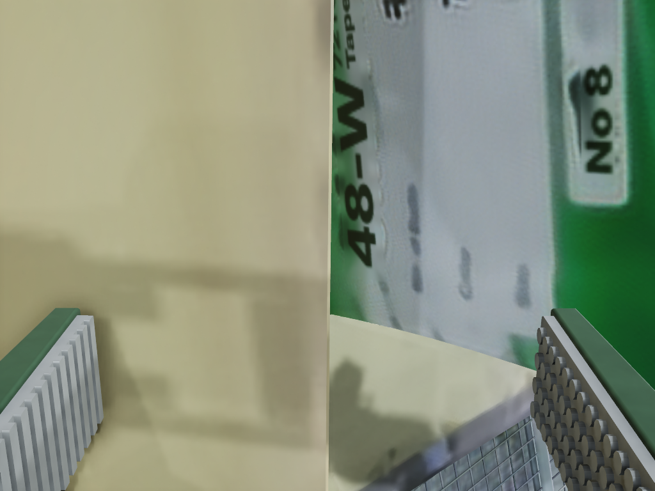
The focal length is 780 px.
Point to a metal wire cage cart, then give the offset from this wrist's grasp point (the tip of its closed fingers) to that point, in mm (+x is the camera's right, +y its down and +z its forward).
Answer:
(528, 422), offset (522, 441, 1851)

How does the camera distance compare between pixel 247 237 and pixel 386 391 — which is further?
pixel 386 391

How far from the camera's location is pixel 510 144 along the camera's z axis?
32.6 cm

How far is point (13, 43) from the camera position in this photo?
0.481 feet

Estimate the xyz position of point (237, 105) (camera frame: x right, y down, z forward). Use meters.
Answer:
(-0.016, -0.025, 0.140)

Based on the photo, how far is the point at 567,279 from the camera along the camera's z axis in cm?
31.6

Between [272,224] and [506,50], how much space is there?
0.691ft

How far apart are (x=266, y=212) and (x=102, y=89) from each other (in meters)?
0.04

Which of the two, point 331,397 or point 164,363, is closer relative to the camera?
point 164,363

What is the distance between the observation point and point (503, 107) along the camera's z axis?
326 millimetres

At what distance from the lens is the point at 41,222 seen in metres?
0.15

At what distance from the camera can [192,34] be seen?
140mm

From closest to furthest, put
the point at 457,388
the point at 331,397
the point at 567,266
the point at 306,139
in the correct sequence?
the point at 306,139 → the point at 567,266 → the point at 331,397 → the point at 457,388

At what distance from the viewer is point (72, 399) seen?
13.3 centimetres

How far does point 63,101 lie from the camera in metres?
0.15

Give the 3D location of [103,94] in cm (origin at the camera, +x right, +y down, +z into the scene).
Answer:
(-4.2, -2.8, 14.5)

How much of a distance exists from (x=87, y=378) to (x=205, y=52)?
0.207ft

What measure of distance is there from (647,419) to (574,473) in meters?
0.02
